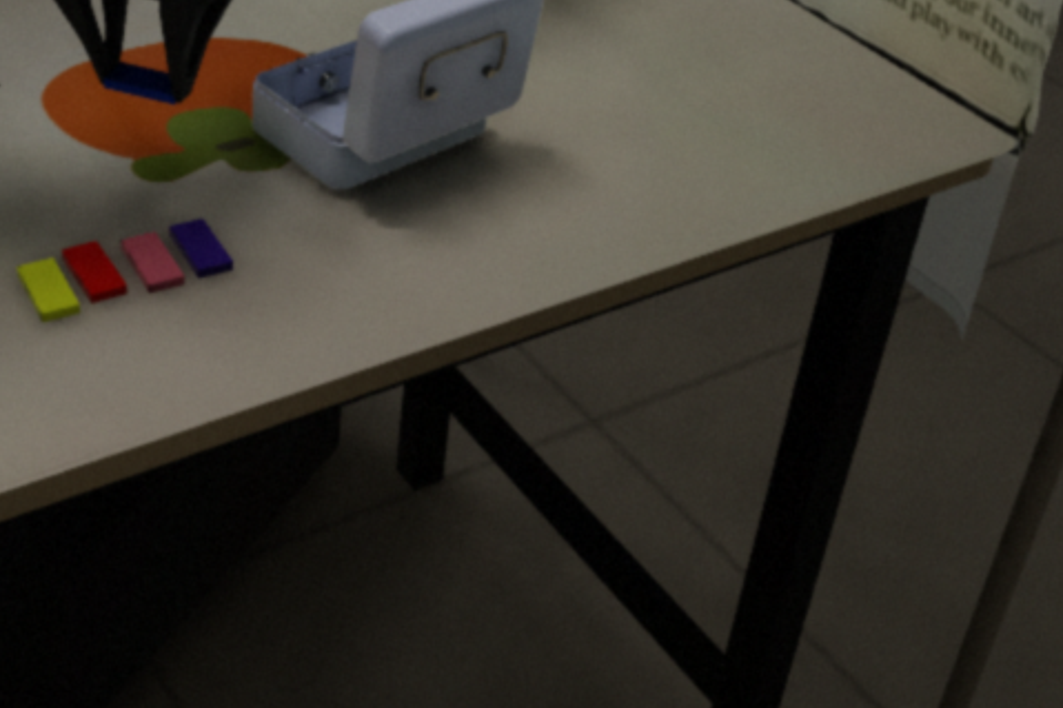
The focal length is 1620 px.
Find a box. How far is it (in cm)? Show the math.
Location: (458, 65)
Edges: (265, 139), (536, 28)
Size in the image = sqrt((536 - 265)^2 + (139 - 28)^2) = 293 px
Physical size ≈ 17.8 cm
Distance = focal length * physical size / size in the image = 1620 * 17.8 / 293 = 98.4 cm
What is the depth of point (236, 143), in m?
1.001
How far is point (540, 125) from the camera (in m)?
1.041
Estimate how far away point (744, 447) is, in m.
1.886
